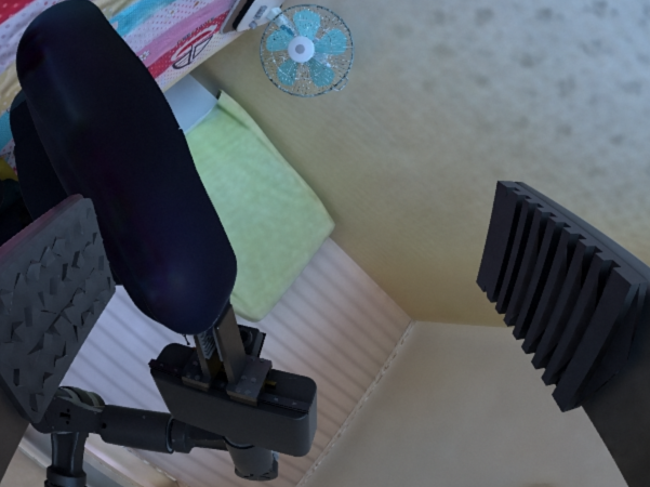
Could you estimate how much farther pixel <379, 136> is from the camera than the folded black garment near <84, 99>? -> Looks like 1502 mm.
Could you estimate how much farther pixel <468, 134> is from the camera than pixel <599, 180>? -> Looks like 264 mm.
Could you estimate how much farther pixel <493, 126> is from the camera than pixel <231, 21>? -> Looks like 182 mm.
